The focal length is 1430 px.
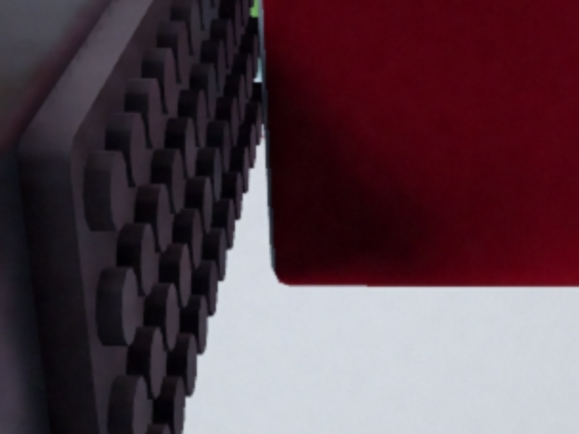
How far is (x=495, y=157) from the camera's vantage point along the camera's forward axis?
80mm

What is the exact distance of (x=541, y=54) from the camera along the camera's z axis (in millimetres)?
77

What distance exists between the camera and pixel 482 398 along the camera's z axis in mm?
227

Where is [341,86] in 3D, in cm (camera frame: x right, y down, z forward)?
(0.3, -0.7, 7.8)

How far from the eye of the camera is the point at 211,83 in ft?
0.261

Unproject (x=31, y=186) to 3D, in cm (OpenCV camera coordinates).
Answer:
(-0.9, -0.1, 5.3)

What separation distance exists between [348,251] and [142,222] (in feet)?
0.071

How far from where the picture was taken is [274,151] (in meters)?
0.081

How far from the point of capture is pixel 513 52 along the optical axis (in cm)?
7.7

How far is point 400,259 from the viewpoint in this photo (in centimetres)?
8.3

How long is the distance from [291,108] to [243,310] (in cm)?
15.9

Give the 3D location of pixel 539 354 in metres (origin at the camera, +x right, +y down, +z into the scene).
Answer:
(0.038, 0.021, 0.218)

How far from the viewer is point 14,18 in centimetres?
6.3

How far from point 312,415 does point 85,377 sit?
0.621ft

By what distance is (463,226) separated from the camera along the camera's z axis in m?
0.082
